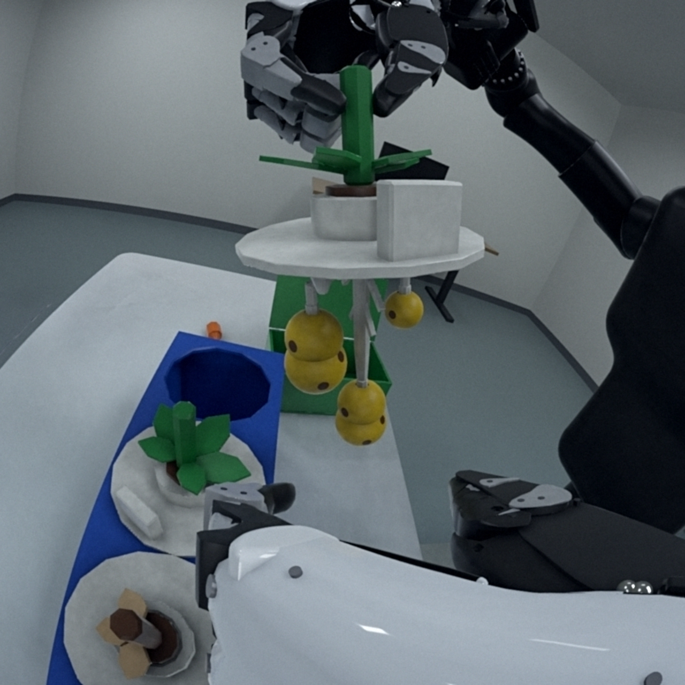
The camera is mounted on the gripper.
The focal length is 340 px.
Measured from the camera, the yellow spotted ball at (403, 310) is 16.0 cm away.
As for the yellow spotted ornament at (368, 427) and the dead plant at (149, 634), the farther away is the yellow spotted ornament.
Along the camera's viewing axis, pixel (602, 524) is 6.1 cm out.
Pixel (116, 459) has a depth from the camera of 18.6 cm.
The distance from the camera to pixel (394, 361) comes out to 205.4 cm.
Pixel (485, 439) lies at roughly 169.0 cm from the camera.
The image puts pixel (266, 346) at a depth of 47.8 cm.
